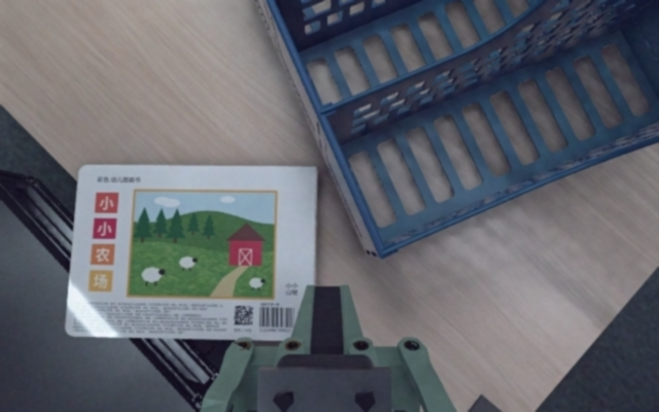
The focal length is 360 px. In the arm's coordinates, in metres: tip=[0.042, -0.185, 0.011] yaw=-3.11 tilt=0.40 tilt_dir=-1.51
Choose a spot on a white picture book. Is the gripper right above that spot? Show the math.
White picture book: pixel (183, 227)
Where the gripper would land: (329, 288)
Error right in the picture ≈ -0.107 m
Error up in the picture ≈ 0.045 m
Picture right, in the arm's axes = (cos(yaw), sin(yaw)) = (cos(-3.11), sin(-3.11)) = (-1.000, -0.032)
Picture up, in the arm's axes = (-sin(yaw), cos(yaw)) = (0.032, -1.000)
Move = error right × picture right + error up × picture up = -0.107 × (-1.000, -0.032) + 0.045 × (0.032, -1.000) = (0.108, -0.042) m
Target = tip + move = (0.042, -0.185) + (0.108, -0.042) = (0.150, -0.227) m
Length of the move = √(0.108² + (-0.042)²) = 0.116 m
Lined up (within 0.02 m)? 0.116 ≥ 0.02, so no
